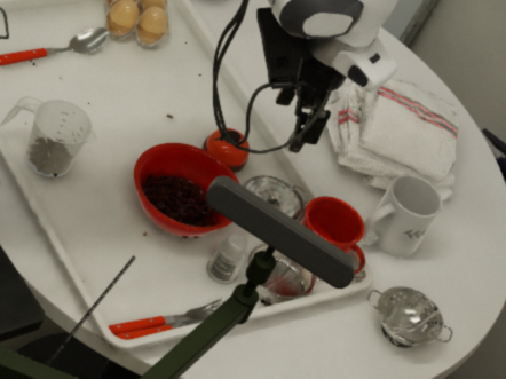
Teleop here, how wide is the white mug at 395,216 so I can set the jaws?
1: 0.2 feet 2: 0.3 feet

2

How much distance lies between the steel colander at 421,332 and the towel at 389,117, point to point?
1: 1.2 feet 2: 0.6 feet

1

